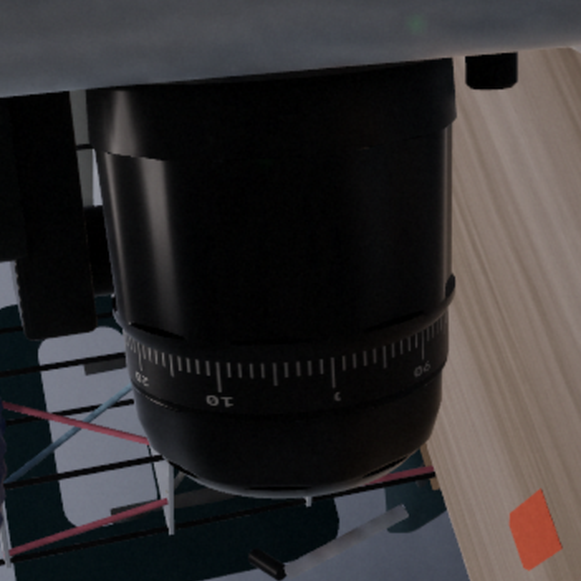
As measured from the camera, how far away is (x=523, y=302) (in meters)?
0.36

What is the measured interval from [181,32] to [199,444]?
0.06 meters

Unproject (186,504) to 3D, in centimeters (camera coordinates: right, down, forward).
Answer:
(-12.9, 26.3, 136.6)

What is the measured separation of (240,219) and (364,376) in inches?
0.93

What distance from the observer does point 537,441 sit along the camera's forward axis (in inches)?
14.46

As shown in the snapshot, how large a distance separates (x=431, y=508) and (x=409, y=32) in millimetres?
1192

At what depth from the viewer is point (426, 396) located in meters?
0.13

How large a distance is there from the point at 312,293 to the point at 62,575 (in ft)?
4.14

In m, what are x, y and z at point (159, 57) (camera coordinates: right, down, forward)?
(-0.011, -0.019, 0.091)

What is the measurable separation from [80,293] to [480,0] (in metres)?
0.09

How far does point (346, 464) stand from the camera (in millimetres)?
129

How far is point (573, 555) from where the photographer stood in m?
0.35

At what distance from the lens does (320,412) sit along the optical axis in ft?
0.41

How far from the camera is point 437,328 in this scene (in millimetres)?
134

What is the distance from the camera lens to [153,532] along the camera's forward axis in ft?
3.49

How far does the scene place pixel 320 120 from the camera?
0.12 meters

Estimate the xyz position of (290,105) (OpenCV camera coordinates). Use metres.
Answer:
(0.000, -0.019, 0.114)
